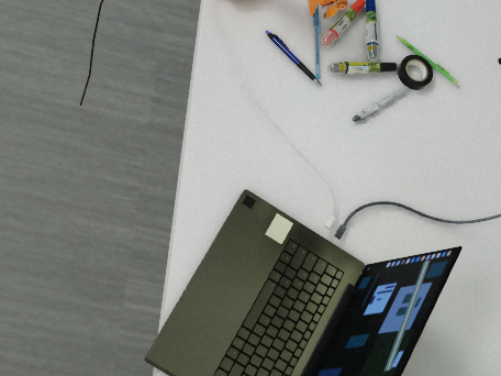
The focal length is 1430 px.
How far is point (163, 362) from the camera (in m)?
2.22
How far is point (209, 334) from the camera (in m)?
2.27
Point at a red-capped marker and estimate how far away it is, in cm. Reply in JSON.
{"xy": [337, 31], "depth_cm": 256.1}
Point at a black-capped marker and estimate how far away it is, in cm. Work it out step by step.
Pixel: (354, 68)
Edge pixels: (327, 67), (380, 67)
Size in pixels = 380 - 327 = 53 px
Real size ≈ 10.0 cm
Distance from the camera = focal length * real size / size in pixels = 1430 * 10.0 / 53 = 269.8 cm
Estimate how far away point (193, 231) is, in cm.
233.9
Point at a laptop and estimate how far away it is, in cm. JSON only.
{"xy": [270, 314], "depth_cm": 232.2}
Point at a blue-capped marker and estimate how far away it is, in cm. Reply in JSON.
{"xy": [371, 36], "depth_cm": 258.7}
